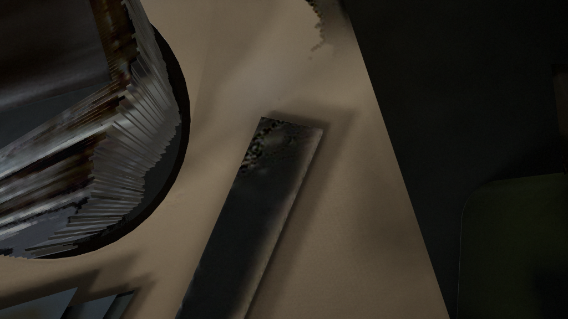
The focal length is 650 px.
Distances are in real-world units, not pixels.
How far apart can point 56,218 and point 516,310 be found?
499mm

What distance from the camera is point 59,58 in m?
0.159

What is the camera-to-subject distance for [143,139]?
22.6 centimetres

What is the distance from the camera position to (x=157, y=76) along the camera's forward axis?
204mm

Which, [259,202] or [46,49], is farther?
[259,202]

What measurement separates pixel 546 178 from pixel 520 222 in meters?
0.048

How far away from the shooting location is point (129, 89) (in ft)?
0.561

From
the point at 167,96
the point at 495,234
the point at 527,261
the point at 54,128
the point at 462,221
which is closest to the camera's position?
the point at 54,128

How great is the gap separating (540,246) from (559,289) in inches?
1.86

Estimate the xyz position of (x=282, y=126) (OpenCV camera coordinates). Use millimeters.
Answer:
(-1, -13, 245)

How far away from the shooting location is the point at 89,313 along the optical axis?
0.776 ft

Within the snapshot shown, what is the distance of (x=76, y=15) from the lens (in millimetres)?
160

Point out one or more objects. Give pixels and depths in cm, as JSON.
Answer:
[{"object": "short dark bar", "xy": [244, 247], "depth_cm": 24.0}]

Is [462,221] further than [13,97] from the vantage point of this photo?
Yes

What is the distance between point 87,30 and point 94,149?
1.36 inches

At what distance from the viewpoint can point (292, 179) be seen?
0.244 metres

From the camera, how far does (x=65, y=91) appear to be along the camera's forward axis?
0.159 metres

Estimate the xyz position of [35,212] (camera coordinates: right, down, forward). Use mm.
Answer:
(-78, 17, 203)
